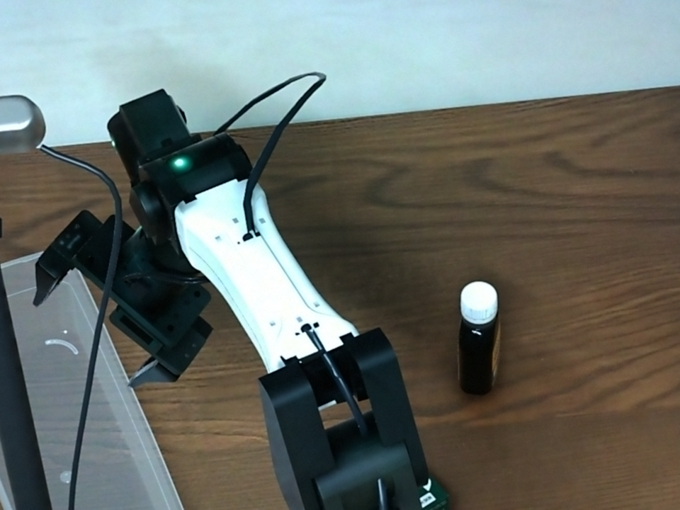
Pixel (x=224, y=506) appears at a camera distance of 2.31 m.
Seen from the camera, the dark bottle near (x=471, y=370) lies at a depth of 2.33 m.
Measured in 3D, the distance from the dark bottle near (x=471, y=370) to pixel (x=493, y=414) is 0.05 m.
The distance from the camera to pixel (x=30, y=165) comes out to 2.54 m.
Pixel (x=557, y=287) lies at a distance from pixel (x=224, y=506) of about 0.36 m.
